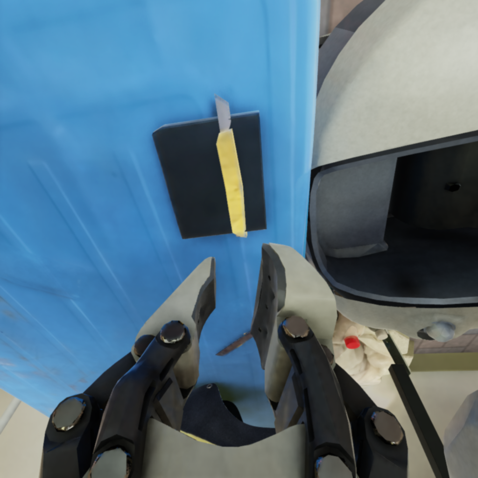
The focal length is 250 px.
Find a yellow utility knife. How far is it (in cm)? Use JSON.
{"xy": [231, 176], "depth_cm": 12.8}
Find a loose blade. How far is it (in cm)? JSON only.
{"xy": [236, 342], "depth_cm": 23.9}
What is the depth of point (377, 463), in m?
0.060
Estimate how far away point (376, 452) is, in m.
0.062
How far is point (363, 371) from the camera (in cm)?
101.4
